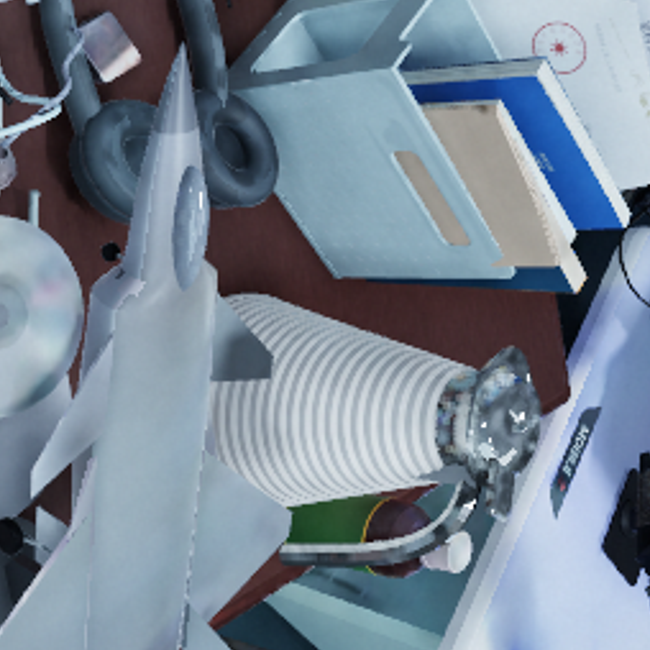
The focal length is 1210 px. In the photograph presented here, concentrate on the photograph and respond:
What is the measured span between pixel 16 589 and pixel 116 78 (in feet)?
1.164

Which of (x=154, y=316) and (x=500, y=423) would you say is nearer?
(x=154, y=316)

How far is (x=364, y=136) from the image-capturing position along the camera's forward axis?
86.4 cm

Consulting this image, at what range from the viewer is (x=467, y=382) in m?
0.784

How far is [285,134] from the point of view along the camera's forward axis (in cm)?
90.9

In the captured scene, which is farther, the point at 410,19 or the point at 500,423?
the point at 410,19

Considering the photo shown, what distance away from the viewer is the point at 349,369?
0.826 m

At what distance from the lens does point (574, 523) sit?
1342mm

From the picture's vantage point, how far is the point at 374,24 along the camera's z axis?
0.941 meters

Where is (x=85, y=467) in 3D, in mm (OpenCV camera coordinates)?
(-117, 69, 600)

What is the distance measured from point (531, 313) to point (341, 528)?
418mm

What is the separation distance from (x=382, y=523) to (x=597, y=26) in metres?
0.402

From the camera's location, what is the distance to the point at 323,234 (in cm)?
98.9

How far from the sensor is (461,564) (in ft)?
2.914

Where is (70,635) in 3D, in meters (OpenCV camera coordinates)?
(-0.129, 0.157, 0.633)

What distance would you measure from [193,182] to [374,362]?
307 mm
